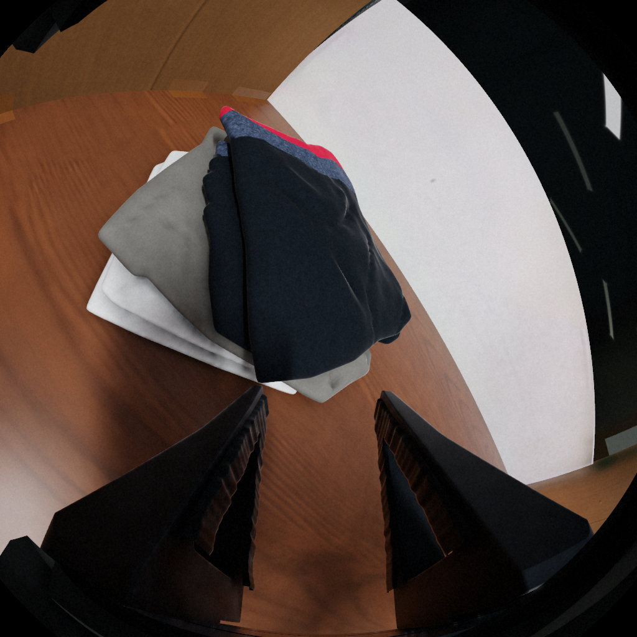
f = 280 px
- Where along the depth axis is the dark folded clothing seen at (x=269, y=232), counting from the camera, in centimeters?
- 18.9 cm
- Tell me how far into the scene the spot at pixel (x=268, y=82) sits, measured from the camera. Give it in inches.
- 16.7 in
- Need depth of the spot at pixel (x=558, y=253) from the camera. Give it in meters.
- 0.438 m
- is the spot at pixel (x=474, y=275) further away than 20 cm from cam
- Yes
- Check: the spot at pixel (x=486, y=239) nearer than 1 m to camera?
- Yes
